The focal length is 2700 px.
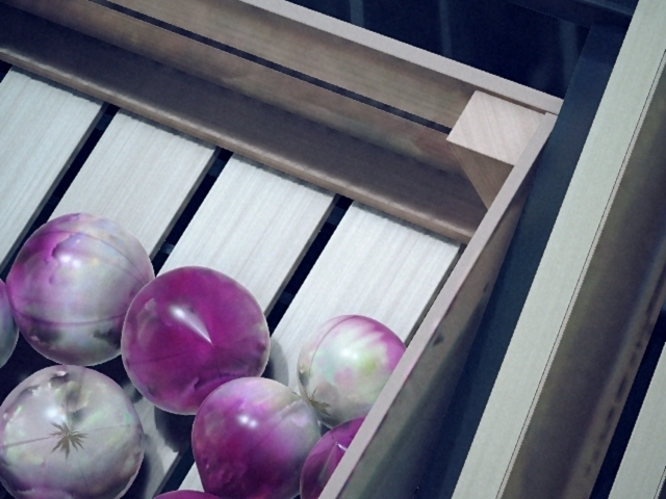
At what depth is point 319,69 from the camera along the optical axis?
48.33 inches

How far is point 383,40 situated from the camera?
1167mm

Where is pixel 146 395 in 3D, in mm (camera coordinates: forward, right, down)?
(1226, -85, 66)

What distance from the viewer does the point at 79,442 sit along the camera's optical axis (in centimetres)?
120.3

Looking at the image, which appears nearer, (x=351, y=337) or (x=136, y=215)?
(x=351, y=337)

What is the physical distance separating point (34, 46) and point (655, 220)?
404mm

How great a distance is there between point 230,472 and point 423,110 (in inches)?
7.17

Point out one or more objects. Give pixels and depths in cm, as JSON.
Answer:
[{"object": "onion", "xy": [201, 337], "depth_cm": 120.3}]

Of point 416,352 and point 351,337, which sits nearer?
point 416,352

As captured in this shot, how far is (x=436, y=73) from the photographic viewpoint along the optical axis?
1.152 m

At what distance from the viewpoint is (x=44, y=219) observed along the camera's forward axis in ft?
6.879

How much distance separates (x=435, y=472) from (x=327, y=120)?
23.1 centimetres

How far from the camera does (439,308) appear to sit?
1.095 m

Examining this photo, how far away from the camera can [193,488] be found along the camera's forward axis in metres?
1.240

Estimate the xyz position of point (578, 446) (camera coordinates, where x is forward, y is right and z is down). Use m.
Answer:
(1.119, 0.102, 0.082)

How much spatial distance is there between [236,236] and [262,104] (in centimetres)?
6.7

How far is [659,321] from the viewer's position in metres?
1.215

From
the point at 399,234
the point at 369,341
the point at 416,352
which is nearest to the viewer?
the point at 416,352
